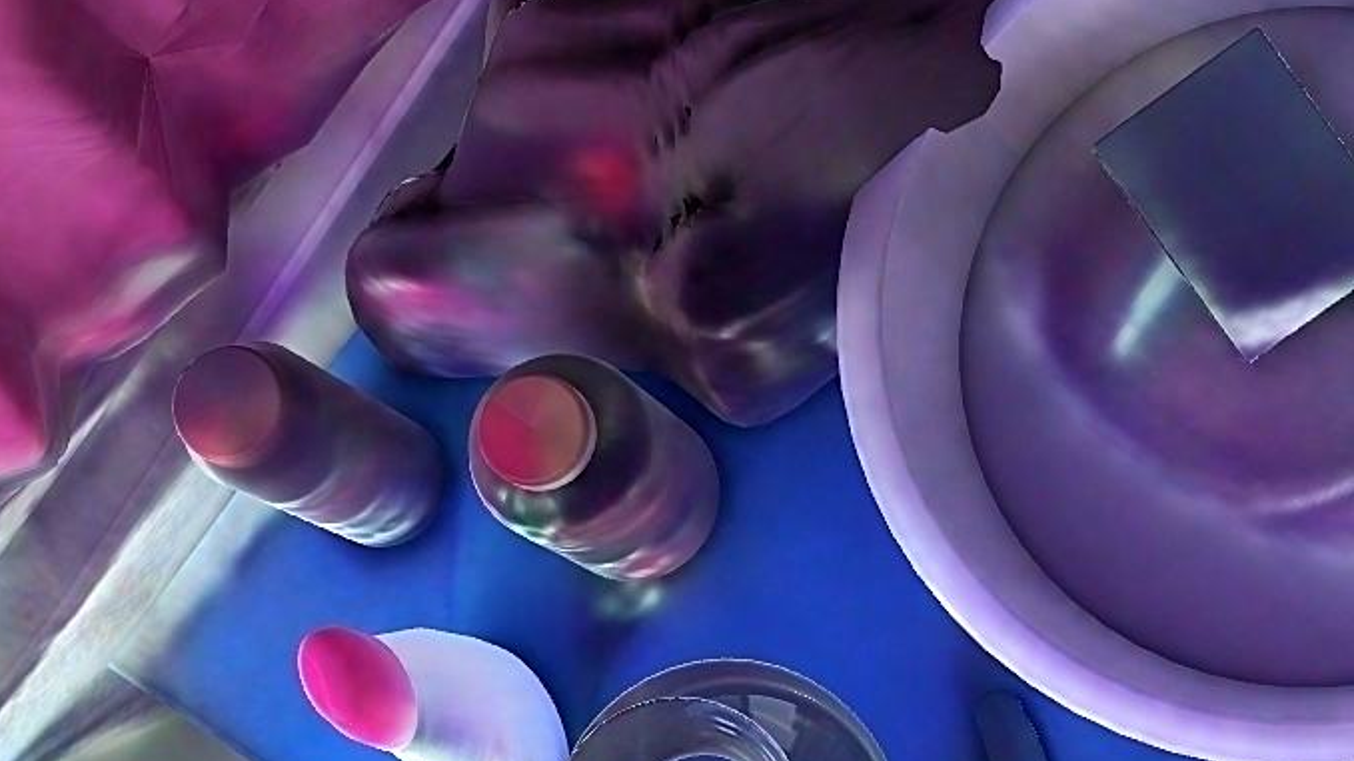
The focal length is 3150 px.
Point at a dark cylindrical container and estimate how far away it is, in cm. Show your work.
Location: (266, 416)
Edges: (281, 508), (337, 377)
Apparent size = √((337 − 281)² + (508 − 377)²) = 142 px
True size ≈ 6.2 cm
Distance = focal length × true size ÷ apparent size = 3150 × 6.2 ÷ 142 = 137.5 cm
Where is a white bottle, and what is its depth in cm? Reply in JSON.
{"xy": [510, 714], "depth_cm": 137.8}
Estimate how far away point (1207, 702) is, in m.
1.285
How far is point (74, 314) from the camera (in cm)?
133.8
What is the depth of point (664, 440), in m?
1.351
